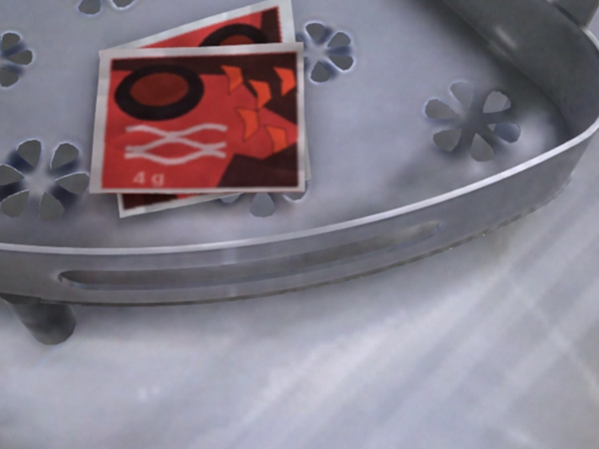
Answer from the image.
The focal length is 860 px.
| measured depth of the spot at pixel (419,66) (metres) | 0.262 |
| Distance (the spot at pixel (117,48), the spot at pixel (419,66)) (metres) | 0.092 |
| farther one between the spot at pixel (117,48) and the spot at pixel (90,293) | spot at pixel (117,48) |
| distance the red packet at (178,149) to the spot at pixel (277,159) (metres) | 0.027 |
| the red packet at (178,149) z-depth (metres) | 0.235 |
